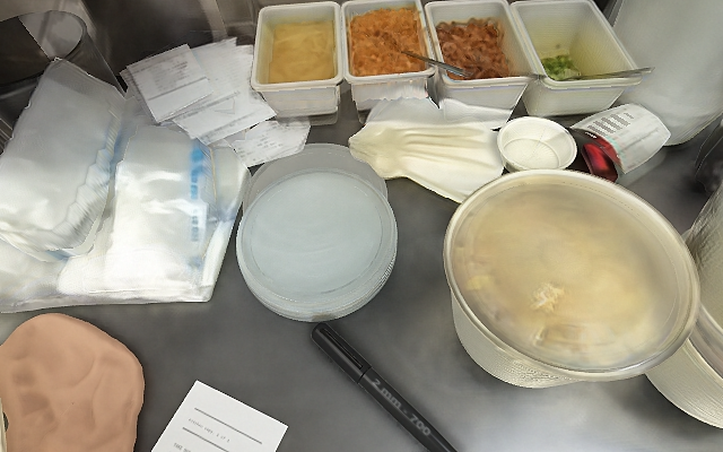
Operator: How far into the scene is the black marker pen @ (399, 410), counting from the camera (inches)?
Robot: 11.4 inches
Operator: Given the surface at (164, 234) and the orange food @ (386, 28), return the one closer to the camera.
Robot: the surface at (164, 234)
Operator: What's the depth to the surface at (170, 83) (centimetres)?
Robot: 40.4 centimetres
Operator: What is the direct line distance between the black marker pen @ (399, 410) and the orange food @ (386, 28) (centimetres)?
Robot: 36.8 centimetres
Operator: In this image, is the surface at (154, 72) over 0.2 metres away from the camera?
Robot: yes
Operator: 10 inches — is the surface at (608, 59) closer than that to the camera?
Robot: no
